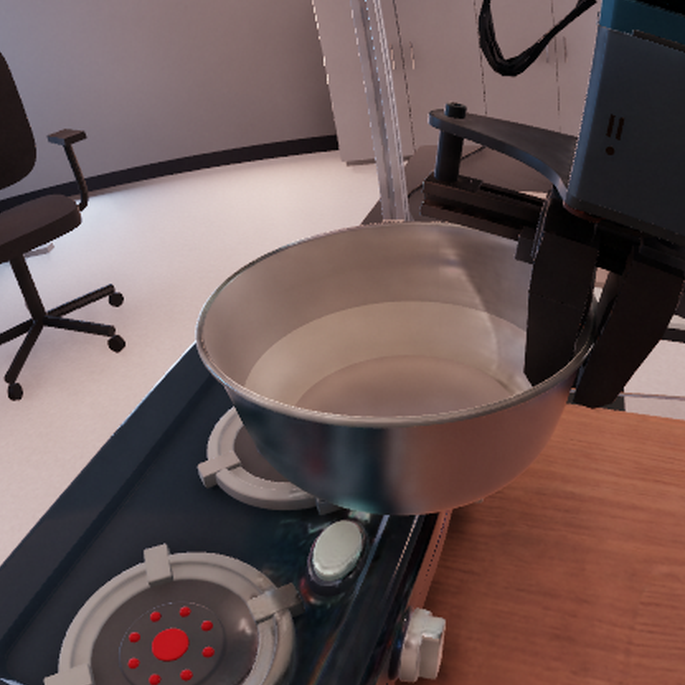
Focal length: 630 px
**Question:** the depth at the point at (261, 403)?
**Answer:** 14.9 cm.

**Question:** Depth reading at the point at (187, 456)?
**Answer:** 27.3 cm.

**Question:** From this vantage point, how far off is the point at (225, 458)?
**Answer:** 25.8 cm.

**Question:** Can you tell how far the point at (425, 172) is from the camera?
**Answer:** 75.7 cm.

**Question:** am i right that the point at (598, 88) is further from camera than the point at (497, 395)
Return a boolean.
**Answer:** False

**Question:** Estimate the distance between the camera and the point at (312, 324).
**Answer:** 24.2 cm.

